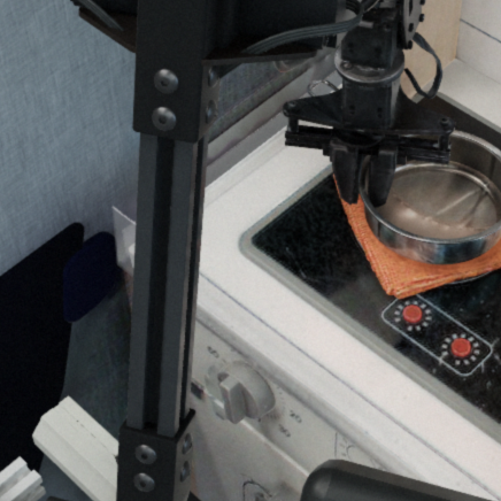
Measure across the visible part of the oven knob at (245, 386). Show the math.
Real span ≈ 4.1 cm
Endpoints: (238, 358), (253, 419)
Span in the image = √((253 − 238)² + (419 − 358)²) = 63 px
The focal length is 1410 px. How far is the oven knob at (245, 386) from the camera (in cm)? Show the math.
Distance from the camera = focal length × real span / span in the image = 1410 × 4.1 / 63 = 91.8 cm
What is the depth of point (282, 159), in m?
0.946
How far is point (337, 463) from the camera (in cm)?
35.6
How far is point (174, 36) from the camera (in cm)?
47.5
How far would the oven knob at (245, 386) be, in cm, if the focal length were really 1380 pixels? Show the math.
Distance from the camera = focal length × real span / span in the image = 1380 × 4.1 / 63 = 89.8 cm
